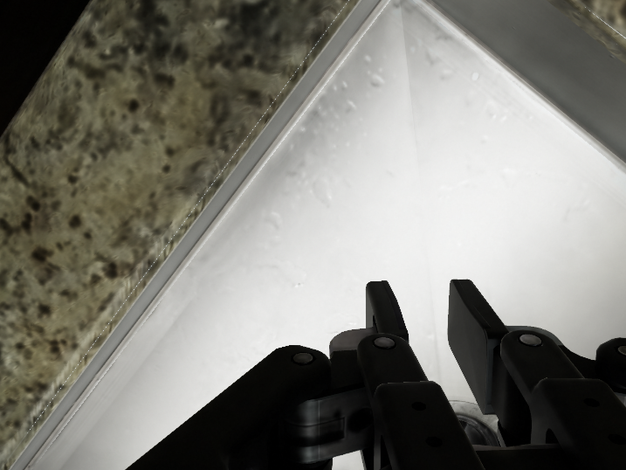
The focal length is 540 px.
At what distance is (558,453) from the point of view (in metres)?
0.092

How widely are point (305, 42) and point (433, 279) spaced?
0.242 m

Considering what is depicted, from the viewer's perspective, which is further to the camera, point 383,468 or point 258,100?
point 258,100

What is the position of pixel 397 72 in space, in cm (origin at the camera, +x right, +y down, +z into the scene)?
(5.9, -11.4, 36.8)

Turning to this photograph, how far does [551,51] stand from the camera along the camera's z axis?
28.3 centimetres

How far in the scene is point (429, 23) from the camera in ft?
1.176

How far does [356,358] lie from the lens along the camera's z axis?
12.8 cm

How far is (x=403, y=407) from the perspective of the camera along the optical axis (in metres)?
0.092

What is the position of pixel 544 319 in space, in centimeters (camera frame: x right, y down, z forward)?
(17.3, 6.2, 41.6)

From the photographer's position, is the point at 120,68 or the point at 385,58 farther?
the point at 385,58

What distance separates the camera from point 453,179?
0.389m

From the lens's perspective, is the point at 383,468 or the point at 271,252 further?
the point at 271,252

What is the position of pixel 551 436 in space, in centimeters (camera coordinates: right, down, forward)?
(4.1, 3.4, 9.8)

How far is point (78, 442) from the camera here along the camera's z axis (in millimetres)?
451

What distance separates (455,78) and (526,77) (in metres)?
0.046

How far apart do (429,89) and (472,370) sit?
0.267 meters

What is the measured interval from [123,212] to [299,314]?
8.13 inches

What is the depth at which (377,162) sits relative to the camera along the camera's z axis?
0.386 meters

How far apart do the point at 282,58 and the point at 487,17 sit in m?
0.150

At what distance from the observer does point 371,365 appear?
0.113 meters

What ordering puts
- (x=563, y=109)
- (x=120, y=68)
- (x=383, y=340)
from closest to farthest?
(x=383, y=340), (x=120, y=68), (x=563, y=109)

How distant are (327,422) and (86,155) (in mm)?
171

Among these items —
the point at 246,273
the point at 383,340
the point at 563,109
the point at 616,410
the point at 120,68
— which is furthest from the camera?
the point at 246,273
